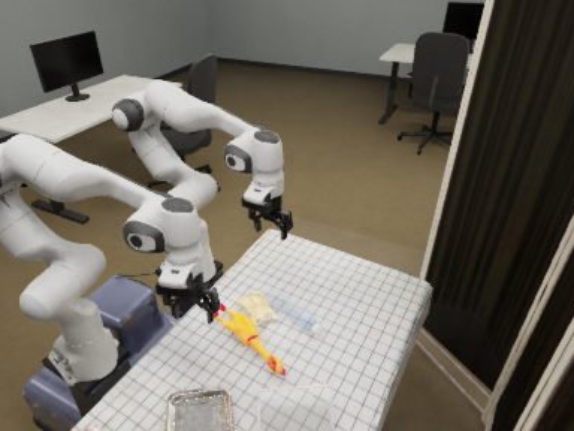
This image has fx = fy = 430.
**Check whether the distance from the camera to the clear blue plastic bottle at column 284, row 301 is below 0.8 metres.**
Nope.

**Range to the spot at column 121, row 367, in m?**
1.30 metres.

**Guess how far the spot at column 338, row 361 is from the lens. Measure in m.**
1.34 metres.

**what is distance between the tan snack bag at column 256, row 301 and the orange rubber chicken at column 250, row 334
Measure in m.**
0.17 metres.

**How far into the scene is the spot at column 82, row 359, counting from the camera, in m?**
1.19 metres.

**dist the spot at column 123, row 329 to the clear blue plastic bottle at column 284, row 301, in m?**
0.56 metres.

**How do the spot at column 443, row 225 and the spot at column 233, row 349 compare, which is closer to the camera?**
The spot at column 233, row 349.

